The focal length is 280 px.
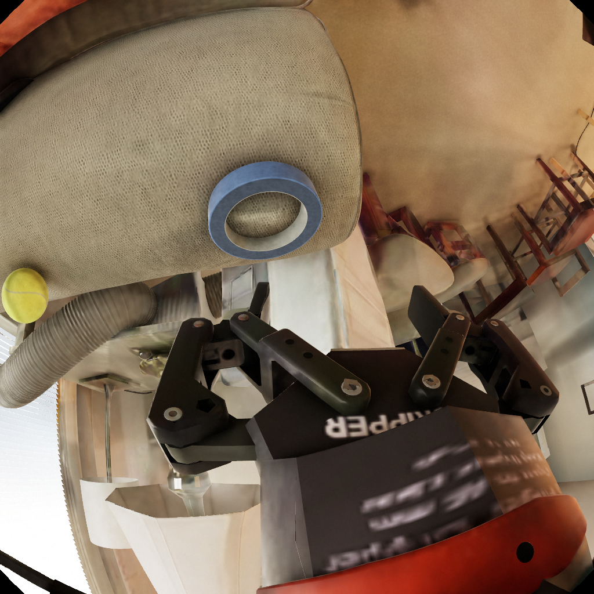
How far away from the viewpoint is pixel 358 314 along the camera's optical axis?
0.461 metres

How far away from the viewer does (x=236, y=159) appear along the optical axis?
21.5 centimetres

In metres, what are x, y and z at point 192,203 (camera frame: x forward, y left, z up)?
(0.229, 0.094, 0.084)

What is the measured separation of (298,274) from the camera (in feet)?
1.397

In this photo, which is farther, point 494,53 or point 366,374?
point 494,53

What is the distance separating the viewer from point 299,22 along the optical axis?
223 mm

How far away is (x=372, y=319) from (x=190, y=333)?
465 mm

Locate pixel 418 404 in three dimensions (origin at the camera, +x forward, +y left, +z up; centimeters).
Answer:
(7.4, -3.6, -3.2)

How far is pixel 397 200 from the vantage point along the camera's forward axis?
1228 mm

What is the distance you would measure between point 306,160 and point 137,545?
0.693m

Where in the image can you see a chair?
(578,224)

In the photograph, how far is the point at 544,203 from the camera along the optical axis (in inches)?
44.40

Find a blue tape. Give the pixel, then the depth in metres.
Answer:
[269, 178], 0.203 metres

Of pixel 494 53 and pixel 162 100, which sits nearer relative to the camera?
pixel 162 100

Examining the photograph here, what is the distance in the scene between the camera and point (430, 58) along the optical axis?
1.997ft

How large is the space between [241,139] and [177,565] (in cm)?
64.3

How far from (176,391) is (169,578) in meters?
0.585

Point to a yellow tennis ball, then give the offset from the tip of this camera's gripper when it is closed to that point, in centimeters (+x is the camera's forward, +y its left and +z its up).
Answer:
[30,303], offset (2.9, 31.4, -1.2)

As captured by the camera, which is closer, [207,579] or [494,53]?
[207,579]

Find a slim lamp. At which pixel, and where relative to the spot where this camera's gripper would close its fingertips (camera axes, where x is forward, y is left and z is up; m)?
[108,533], offset (0.247, 0.525, -0.630)

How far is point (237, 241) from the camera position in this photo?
0.873ft
